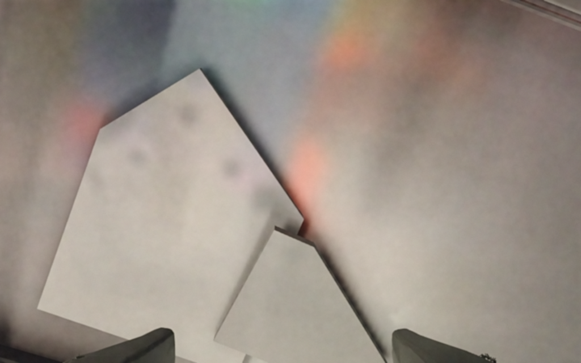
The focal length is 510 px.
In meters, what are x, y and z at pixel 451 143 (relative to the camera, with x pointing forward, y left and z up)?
(0.154, -0.049, 0.012)

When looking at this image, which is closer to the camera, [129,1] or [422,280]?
[129,1]

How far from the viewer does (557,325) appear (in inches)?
6.77

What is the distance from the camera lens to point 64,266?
0.162m

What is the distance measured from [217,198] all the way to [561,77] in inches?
4.24

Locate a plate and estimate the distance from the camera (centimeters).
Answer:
(301,302), 16.0 centimeters

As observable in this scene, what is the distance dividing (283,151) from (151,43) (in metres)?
0.050

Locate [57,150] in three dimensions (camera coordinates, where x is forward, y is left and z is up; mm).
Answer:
(155, 72, 10)

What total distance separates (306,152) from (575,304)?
0.105 meters

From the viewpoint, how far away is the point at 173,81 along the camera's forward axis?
14.9 centimetres

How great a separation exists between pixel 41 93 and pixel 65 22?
22 mm

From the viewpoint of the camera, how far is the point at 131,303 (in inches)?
6.53

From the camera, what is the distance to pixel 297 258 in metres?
0.153

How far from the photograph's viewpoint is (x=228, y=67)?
0.147 metres

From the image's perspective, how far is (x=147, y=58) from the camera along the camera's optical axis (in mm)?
147

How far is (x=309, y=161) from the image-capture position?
15.6 cm
